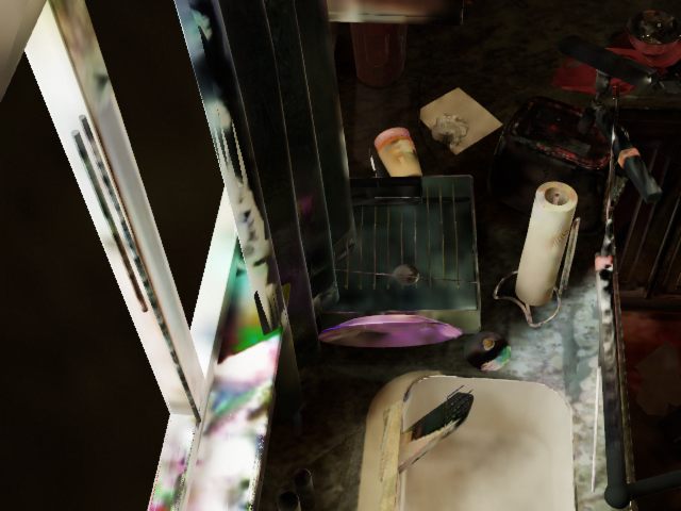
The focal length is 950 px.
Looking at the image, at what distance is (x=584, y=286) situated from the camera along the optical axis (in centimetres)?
184.1

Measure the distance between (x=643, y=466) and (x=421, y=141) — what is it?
1.157 m

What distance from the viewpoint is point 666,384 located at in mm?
2728

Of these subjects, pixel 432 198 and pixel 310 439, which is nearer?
pixel 310 439

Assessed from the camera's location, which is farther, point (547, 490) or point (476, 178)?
point (476, 178)

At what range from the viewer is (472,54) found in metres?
2.256

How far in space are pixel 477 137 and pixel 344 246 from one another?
484 mm

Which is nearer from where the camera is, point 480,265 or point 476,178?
point 480,265

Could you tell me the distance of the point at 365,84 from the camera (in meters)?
2.212

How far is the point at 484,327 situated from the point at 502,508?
13.63 inches

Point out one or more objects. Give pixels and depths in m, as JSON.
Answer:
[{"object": "square napkin", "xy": [483, 118], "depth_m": 2.122}, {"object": "paper towel roll", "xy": [547, 244], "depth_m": 1.657}, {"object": "bowl", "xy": [654, 26], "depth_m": 2.239}, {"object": "dish rack", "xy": [398, 280], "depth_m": 1.734}]

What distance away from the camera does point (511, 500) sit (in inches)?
71.36

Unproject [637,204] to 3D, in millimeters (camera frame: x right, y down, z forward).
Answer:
(769, -131, 2455)

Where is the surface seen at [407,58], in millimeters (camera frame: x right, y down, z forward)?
(158, -470, 2260)

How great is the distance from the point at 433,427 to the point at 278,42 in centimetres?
74.7

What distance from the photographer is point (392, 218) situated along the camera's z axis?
189.8 centimetres

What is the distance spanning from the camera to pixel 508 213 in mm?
1960

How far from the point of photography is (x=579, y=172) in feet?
5.893
